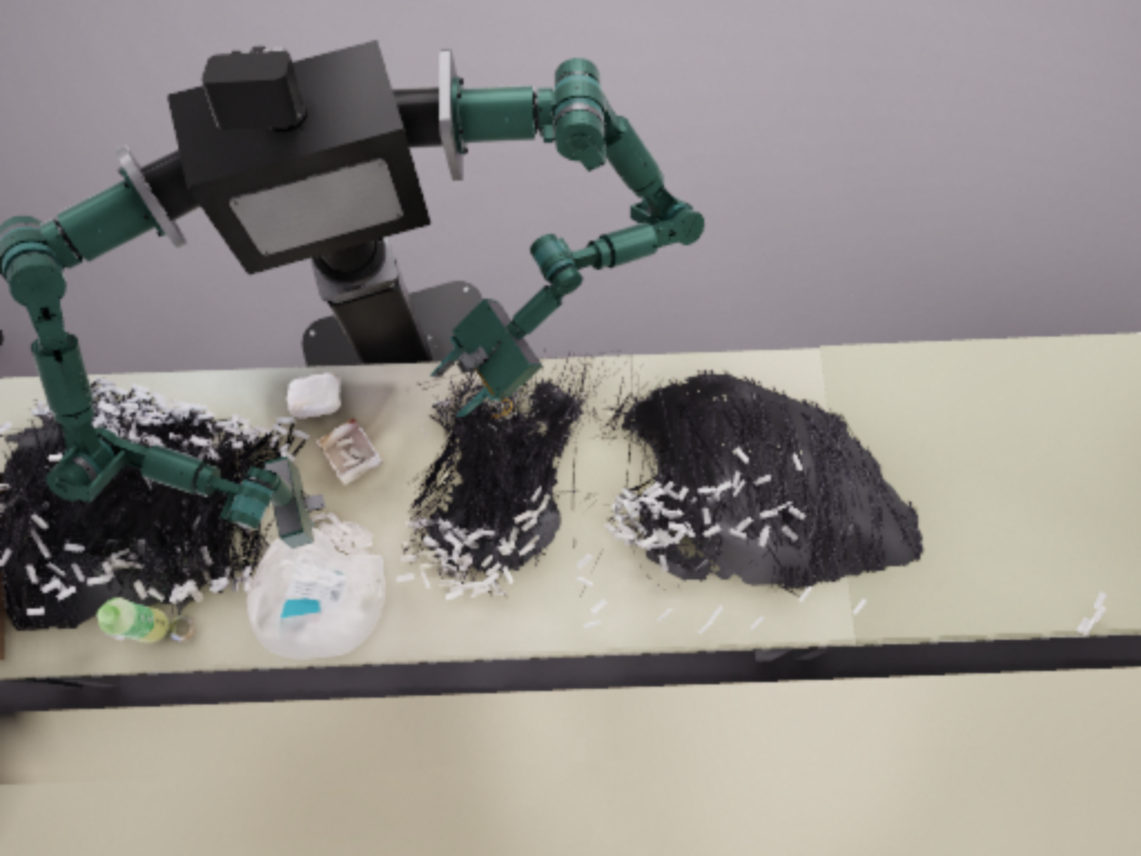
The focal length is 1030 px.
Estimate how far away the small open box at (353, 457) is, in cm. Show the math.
Physical span ≈ 10.8 cm
Edge pixels: (336, 430), (363, 474)
Span in pixels = √((363 − 336)² + (474 − 430)²) = 52 px
Distance = focal length × physical span ÷ span in pixels = 1030 × 10.8 ÷ 52 = 213.9 cm
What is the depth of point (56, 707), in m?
2.677
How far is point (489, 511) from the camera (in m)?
2.022
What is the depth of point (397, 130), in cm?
149.6
